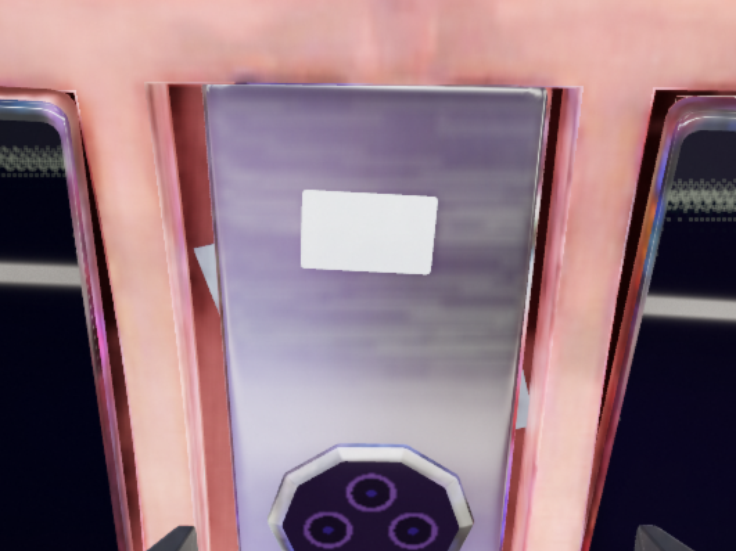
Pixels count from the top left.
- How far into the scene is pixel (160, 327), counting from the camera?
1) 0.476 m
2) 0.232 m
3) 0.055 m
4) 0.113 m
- 2
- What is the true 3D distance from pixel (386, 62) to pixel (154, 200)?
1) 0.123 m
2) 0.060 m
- 2
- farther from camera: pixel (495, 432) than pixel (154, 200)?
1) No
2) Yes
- 2
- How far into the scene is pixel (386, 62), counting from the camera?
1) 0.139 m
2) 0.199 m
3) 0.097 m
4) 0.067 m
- 2
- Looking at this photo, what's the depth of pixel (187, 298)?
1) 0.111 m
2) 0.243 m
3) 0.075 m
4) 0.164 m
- 2
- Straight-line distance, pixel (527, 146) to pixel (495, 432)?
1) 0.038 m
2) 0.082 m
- 2
